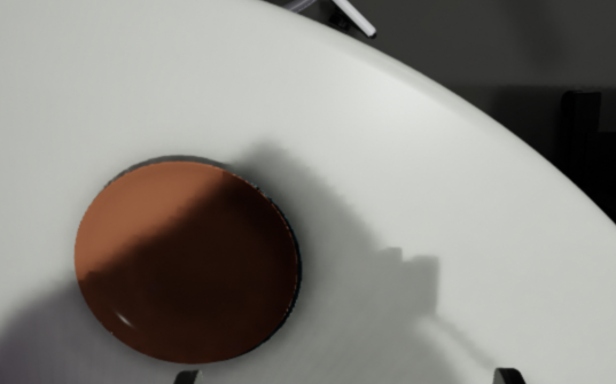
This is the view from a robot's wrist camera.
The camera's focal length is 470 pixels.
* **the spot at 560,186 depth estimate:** 21cm.
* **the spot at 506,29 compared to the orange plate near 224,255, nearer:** The orange plate near 224,255.
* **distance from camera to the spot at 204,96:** 21cm.
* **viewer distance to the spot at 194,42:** 20cm.
